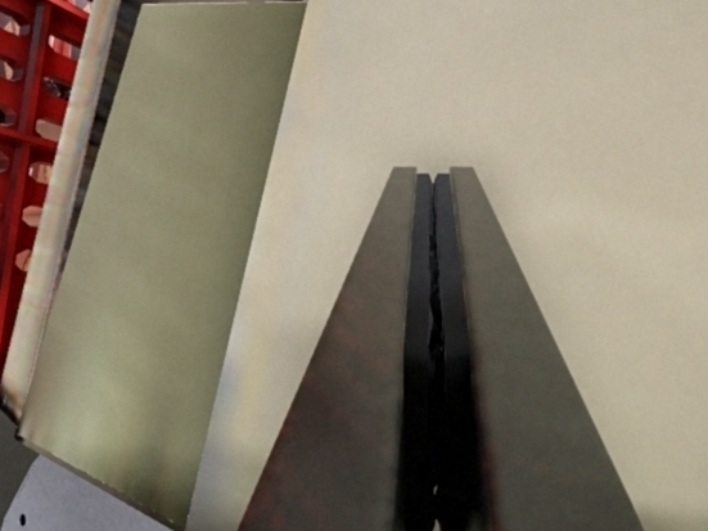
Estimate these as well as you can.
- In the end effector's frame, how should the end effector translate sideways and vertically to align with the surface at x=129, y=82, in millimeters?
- 92 mm to the left, 15 mm up
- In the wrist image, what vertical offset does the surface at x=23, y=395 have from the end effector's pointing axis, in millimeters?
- 74 mm down
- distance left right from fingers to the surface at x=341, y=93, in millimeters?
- 19 mm to the left
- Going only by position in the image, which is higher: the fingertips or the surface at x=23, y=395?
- the fingertips
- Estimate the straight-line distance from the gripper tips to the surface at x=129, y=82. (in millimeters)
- around 125 mm
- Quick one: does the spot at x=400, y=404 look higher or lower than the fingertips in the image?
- lower
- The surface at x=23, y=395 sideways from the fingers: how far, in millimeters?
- 126 mm to the left
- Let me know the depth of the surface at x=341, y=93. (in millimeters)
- around 112 mm
